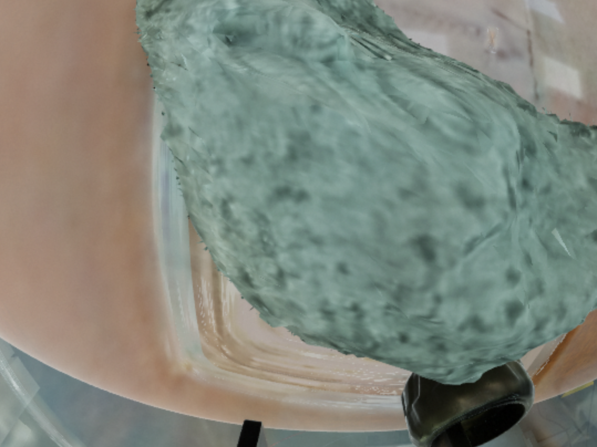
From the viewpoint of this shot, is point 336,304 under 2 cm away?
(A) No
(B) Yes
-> (A)
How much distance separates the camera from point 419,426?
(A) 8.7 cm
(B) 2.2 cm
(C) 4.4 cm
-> (A)
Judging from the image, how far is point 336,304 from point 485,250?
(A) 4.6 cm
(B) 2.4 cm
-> (B)
